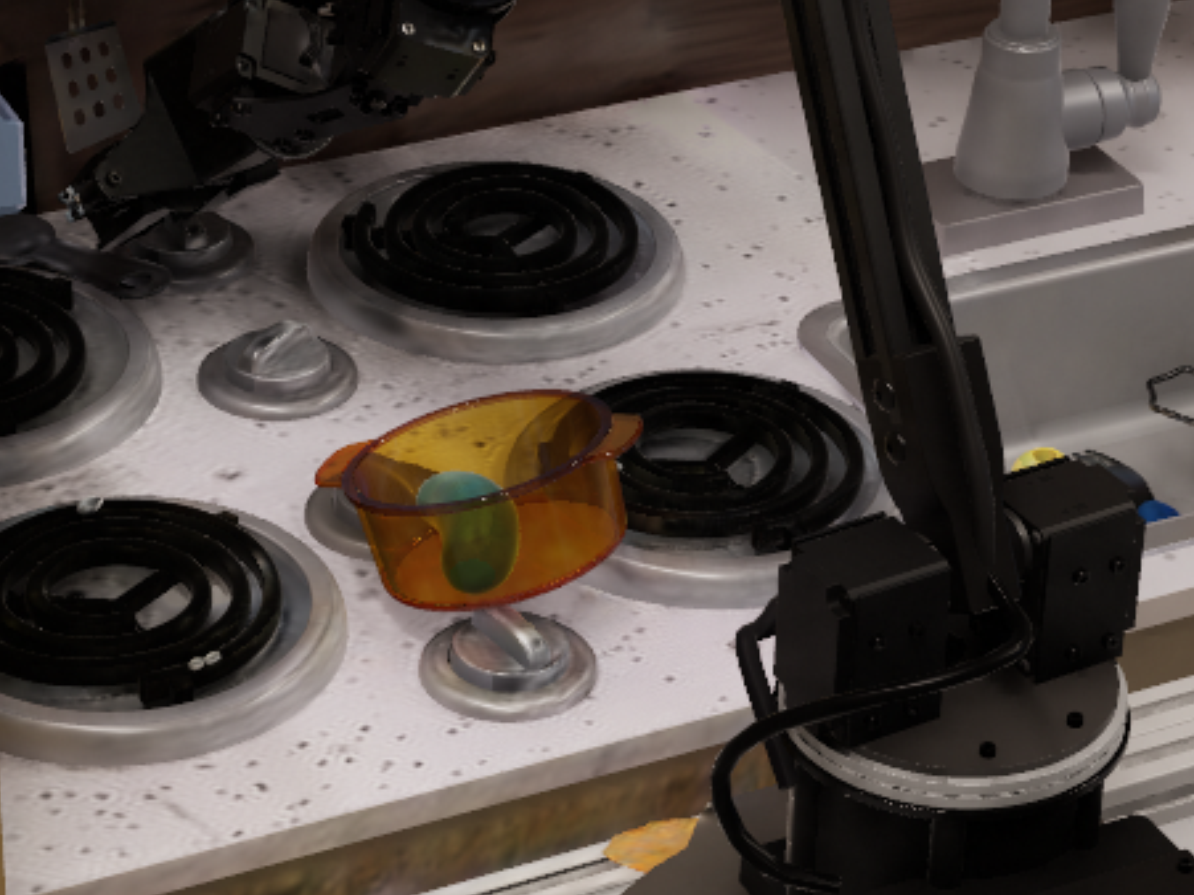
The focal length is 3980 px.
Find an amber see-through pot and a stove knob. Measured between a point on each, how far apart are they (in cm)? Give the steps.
Amber see-through pot: at (562, 435), depth ≈ 127.3 cm
Stove knob: at (289, 369), depth ≈ 135.4 cm
Offset in the image plane ≈ 10.2 cm
Depth offset = 135.4 − 127.3 = 8.1 cm
Total distance = √(offset in the image plane² + depth offset²) = √(10.2² + 8.1²) = 13.0 cm
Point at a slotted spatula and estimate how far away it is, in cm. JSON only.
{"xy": [83, 101], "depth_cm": 137.8}
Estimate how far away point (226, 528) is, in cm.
125.4
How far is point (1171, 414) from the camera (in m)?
1.461
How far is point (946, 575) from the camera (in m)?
1.016
